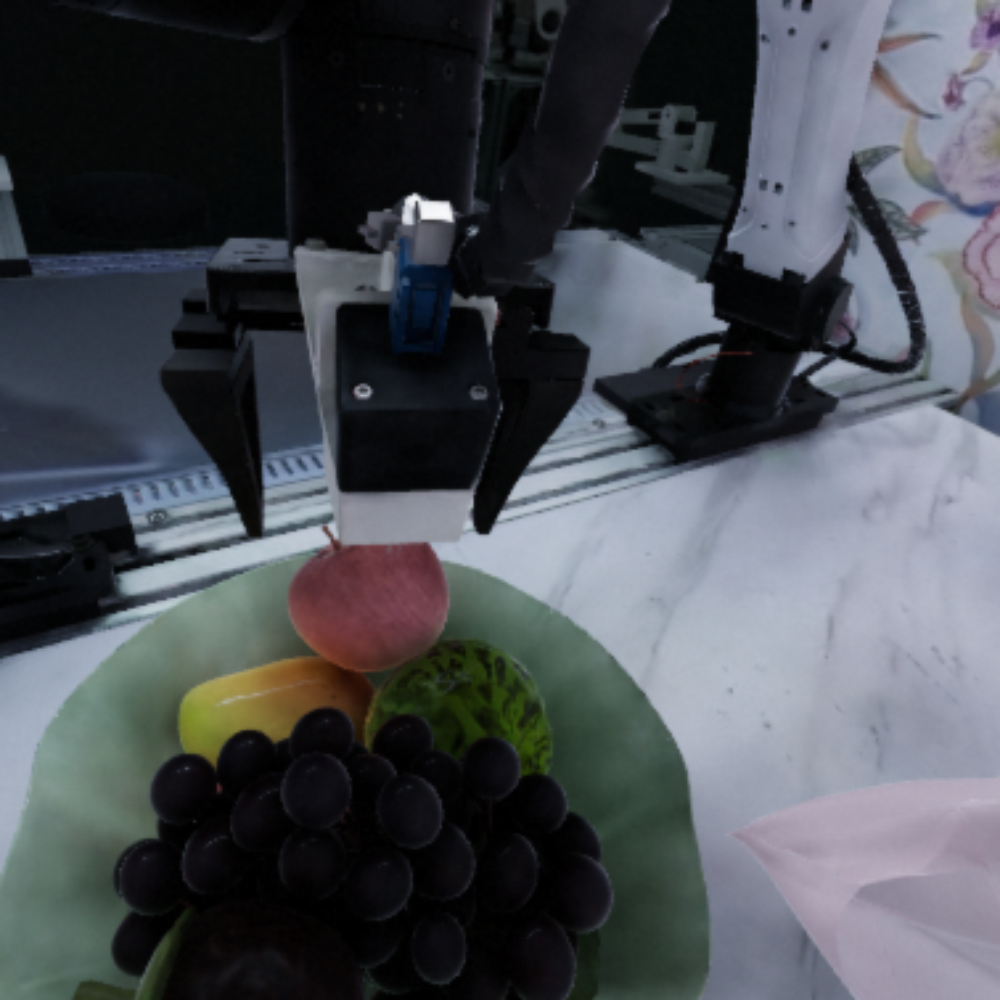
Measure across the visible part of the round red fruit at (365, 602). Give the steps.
Real size ≈ 6.3 cm
Opposite edges: (288, 588), (446, 617)
Size in pixels = √((446 - 288)² + (617 - 588)²) = 161 px
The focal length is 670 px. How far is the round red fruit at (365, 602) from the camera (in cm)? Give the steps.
Depth = focal length × real size / size in pixels = 670 × 6.3 / 161 = 26.2 cm
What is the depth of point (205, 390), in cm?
19.7
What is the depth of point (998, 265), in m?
0.661
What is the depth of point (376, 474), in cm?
13.4
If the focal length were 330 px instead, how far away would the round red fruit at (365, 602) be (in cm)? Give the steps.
Depth = focal length × real size / size in pixels = 330 × 6.3 / 161 = 12.9 cm
